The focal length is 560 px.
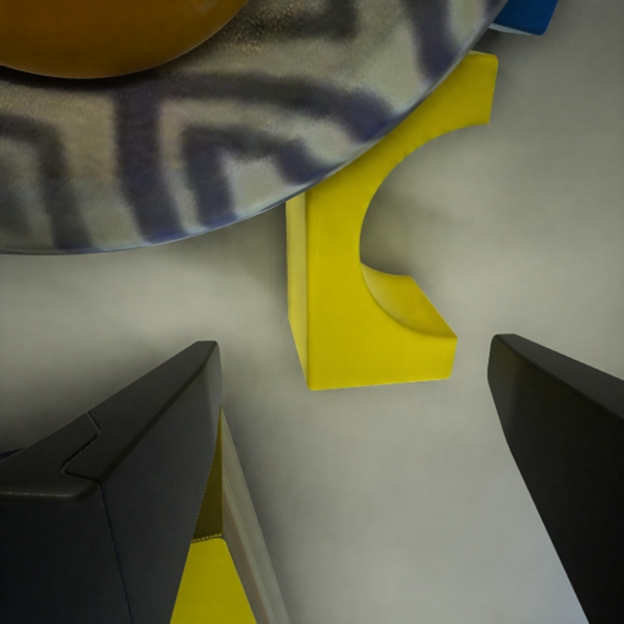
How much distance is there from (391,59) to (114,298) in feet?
0.27

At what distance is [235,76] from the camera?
0.09 meters

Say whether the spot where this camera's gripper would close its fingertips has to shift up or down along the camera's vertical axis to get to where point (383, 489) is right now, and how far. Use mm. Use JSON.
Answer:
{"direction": "down", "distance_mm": 44}

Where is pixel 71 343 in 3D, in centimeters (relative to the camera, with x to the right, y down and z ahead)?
(-5.6, 0.7, 13.0)

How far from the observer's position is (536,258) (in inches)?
5.42

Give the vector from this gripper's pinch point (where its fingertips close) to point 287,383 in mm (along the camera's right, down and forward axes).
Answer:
(-15, 9, 34)

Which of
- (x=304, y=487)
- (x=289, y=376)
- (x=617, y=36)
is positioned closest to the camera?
(x=617, y=36)

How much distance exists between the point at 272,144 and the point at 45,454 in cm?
4.9

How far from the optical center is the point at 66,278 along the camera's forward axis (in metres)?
0.12

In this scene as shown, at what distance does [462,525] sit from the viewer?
0.606 ft

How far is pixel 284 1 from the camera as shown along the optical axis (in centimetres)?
8.9

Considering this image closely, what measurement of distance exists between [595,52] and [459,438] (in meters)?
0.10

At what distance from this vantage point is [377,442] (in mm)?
160

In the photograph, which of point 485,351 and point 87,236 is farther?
point 485,351

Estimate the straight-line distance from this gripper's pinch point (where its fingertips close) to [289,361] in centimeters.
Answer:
3.4

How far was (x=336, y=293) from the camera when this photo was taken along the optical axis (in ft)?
0.33

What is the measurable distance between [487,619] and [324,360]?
168mm

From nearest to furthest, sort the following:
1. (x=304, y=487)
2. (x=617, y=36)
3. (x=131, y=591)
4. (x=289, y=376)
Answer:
(x=131, y=591) < (x=617, y=36) < (x=289, y=376) < (x=304, y=487)

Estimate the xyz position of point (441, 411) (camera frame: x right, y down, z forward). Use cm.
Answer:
(3.7, 2.8, 15.8)

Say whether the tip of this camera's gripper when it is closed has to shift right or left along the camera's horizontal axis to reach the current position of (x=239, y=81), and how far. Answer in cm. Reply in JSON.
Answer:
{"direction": "left", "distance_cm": 1.9}

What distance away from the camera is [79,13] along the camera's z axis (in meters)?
0.07

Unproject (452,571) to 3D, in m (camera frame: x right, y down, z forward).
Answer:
(0.050, 0.091, 0.197)

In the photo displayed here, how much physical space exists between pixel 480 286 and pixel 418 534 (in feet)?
0.30

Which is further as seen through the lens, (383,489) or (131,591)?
(383,489)

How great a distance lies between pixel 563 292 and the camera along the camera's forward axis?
0.14 m

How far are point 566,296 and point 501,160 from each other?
0.04 m

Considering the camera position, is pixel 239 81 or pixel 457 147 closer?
pixel 239 81
